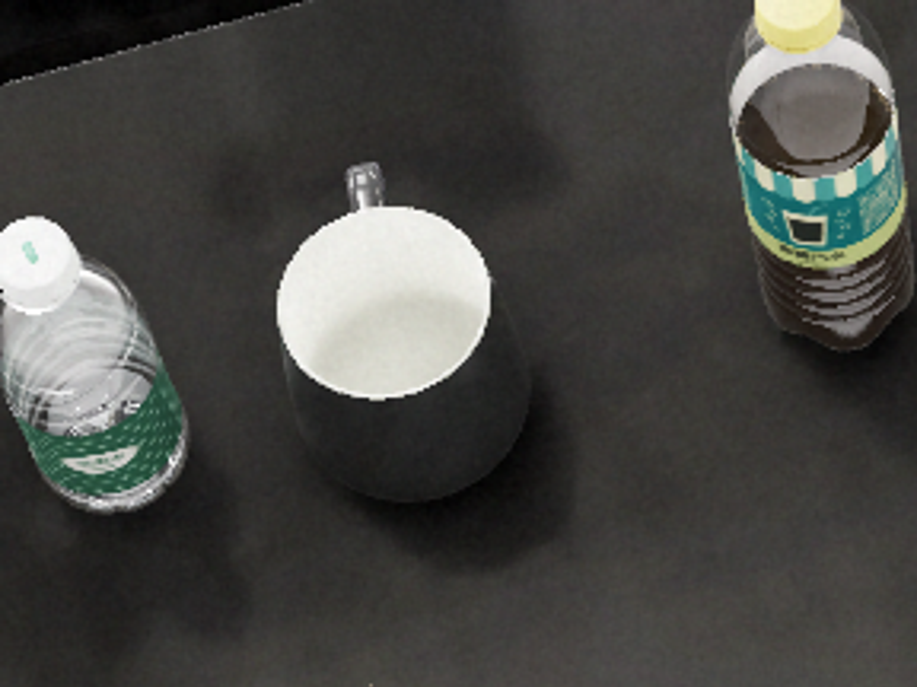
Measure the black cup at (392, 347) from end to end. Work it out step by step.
True span ≈ 11.8 cm
Endpoints: (330, 222), (463, 489)
Apparent span = √((463 − 330)² + (489 − 222)²) = 298 px
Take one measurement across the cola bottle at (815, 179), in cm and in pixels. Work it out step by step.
True span ≈ 6.2 cm
Endpoints: (742, 190), (904, 167)
Apparent span = √((904 − 742)² + (190 − 167)²) = 164 px
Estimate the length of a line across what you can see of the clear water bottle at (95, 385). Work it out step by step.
True span ≈ 5.9 cm
Endpoints: (19, 420), (161, 356)
Apparent span = √((161 − 19)² + (420 − 356)²) = 156 px
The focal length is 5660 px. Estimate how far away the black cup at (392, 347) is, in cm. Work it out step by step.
Distance from the camera = focal length × true span / apparent span = 5660 × 11.8 / 298 = 224.1 cm
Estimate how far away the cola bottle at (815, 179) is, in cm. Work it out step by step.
Distance from the camera = focal length × true span / apparent span = 5660 × 6.2 / 164 = 214.0 cm
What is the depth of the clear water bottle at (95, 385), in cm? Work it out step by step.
Distance from the camera = focal length × true span / apparent span = 5660 × 5.9 / 156 = 214.1 cm
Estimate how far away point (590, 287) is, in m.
2.265
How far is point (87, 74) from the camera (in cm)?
231.2
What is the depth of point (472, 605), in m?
2.211
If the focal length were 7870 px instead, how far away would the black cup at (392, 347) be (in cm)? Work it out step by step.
Distance from the camera = focal length × true span / apparent span = 7870 × 11.8 / 298 = 311.6 cm
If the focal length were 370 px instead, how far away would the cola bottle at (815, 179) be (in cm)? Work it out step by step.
Distance from the camera = focal length × true span / apparent span = 370 × 6.2 / 164 = 14.0 cm
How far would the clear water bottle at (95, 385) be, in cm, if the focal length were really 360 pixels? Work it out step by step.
Distance from the camera = focal length × true span / apparent span = 360 × 5.9 / 156 = 13.6 cm
